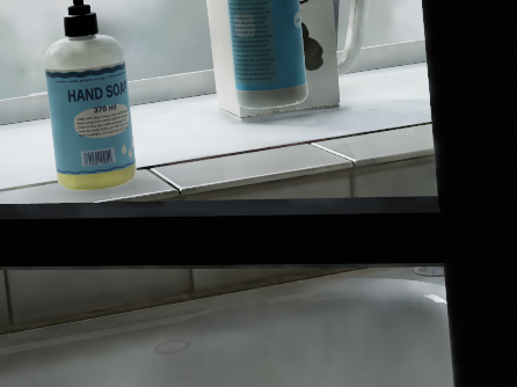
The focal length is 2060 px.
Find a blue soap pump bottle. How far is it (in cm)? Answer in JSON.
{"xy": [73, 89], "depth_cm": 170.7}
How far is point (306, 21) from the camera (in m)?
1.986
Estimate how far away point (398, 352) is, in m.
1.693
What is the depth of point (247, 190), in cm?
172.5
